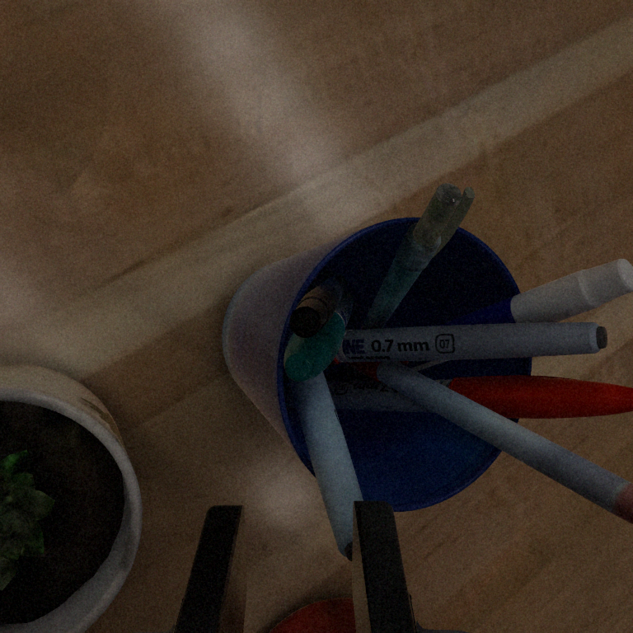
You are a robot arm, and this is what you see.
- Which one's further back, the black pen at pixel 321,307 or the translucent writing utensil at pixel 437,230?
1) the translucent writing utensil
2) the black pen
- 1
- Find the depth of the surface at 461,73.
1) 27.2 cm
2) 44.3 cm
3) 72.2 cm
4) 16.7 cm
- 1
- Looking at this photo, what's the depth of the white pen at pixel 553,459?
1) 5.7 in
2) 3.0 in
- 1
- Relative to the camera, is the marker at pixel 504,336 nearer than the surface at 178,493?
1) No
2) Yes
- 2
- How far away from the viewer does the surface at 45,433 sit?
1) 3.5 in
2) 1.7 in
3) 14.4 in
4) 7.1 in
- 4
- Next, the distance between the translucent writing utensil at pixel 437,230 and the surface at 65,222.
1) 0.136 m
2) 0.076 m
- 1
